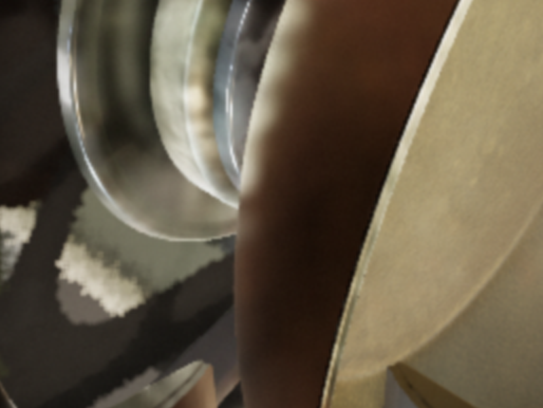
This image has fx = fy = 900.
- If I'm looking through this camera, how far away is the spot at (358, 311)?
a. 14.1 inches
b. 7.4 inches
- b. 7.4 inches
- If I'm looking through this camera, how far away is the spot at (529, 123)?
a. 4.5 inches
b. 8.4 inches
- b. 8.4 inches
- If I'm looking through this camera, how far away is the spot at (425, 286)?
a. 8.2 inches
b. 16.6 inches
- a. 8.2 inches
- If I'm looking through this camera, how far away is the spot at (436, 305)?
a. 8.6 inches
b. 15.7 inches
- a. 8.6 inches
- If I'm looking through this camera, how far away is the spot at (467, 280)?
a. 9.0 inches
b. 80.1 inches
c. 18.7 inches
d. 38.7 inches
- a. 9.0 inches
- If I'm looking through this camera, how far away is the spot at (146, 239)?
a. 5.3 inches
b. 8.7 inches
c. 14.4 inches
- b. 8.7 inches
